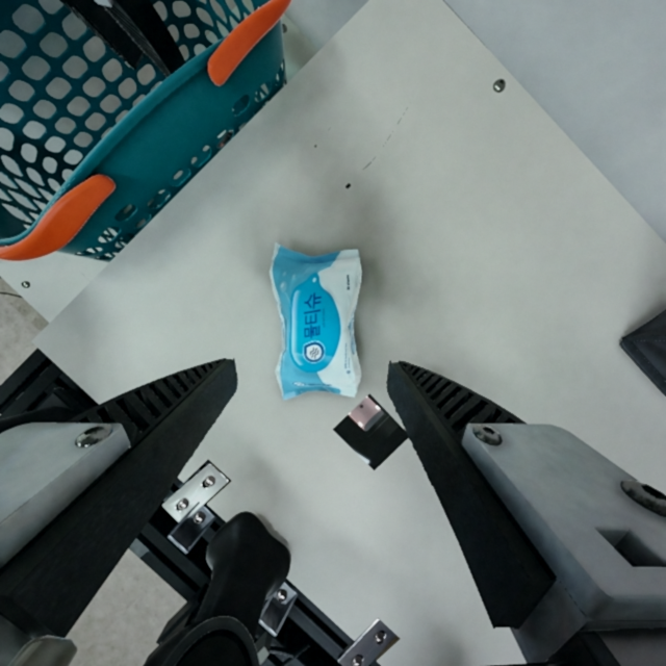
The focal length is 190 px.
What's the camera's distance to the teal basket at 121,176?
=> ~17.6 cm
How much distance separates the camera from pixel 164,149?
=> ~18.4 cm
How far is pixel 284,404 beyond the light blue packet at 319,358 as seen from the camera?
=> ~5.7 cm
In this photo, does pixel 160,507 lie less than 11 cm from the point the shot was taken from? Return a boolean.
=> False
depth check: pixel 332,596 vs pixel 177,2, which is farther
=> Pixel 177,2
